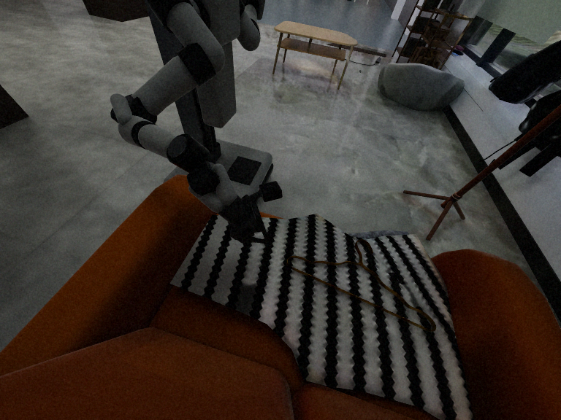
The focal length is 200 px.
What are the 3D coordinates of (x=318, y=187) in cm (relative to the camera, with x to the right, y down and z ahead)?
(25.9, -15.4, 135.4)

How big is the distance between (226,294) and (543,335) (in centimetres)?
68.2

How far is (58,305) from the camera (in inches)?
13.84

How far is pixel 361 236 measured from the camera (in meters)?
0.68

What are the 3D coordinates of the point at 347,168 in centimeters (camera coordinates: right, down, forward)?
(51.6, -31.9, 151.7)

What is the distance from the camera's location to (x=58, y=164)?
4.012 feet

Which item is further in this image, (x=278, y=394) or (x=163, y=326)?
(x=163, y=326)

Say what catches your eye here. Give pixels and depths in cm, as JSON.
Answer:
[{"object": "gold clothes hanger", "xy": [405, 304], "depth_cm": 53.0}, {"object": "brown wooden coat stand", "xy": [524, 141], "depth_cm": 85.2}]

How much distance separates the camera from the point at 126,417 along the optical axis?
0.21m

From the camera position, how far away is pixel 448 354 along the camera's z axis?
489mm

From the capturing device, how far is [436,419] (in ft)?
1.39

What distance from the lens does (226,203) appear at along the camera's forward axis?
39.0 centimetres

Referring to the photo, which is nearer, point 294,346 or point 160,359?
point 160,359

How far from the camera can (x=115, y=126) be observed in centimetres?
151.5

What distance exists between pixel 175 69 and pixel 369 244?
29.25 inches

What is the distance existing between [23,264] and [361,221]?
5.499 ft

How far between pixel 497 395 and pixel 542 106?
176.7cm

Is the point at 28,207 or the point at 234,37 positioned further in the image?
the point at 28,207
